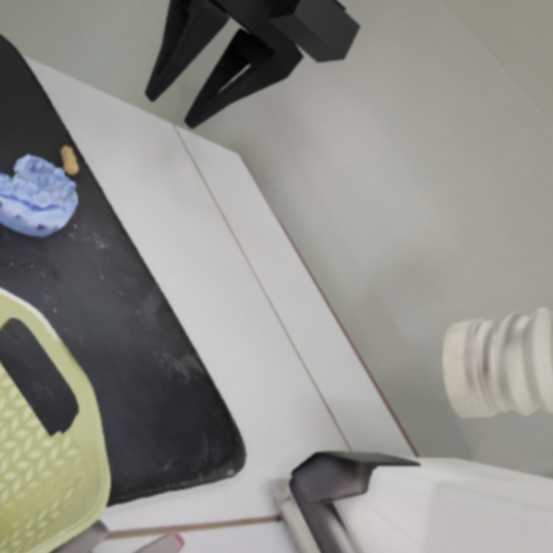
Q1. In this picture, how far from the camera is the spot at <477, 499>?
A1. 44.8 cm.

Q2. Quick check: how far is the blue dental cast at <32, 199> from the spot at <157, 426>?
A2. 15.2 cm.

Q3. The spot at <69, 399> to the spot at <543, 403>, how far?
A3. 28.3 cm.

